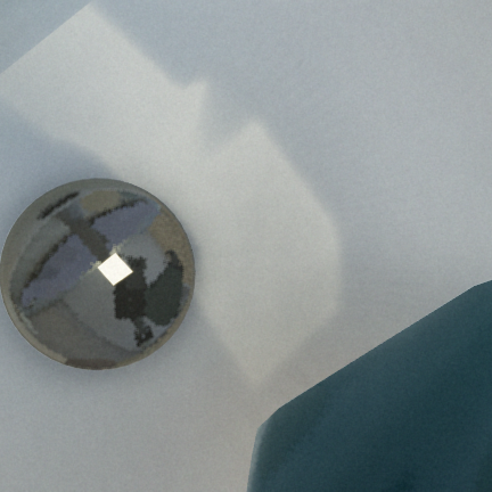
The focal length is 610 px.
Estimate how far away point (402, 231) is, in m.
0.227
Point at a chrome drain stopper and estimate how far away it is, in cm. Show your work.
Position in the image: (121, 245)
Edge pixels: (28, 342), (166, 205)
Size in the image = sqrt((166 - 28)**2 + (342 - 205)**2) = 194 px
True size ~ 6.7 cm
Distance = focal length * true size / size in the image = 610 * 6.7 / 194 = 21.1 cm
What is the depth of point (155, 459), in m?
0.222
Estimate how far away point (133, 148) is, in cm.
22.2
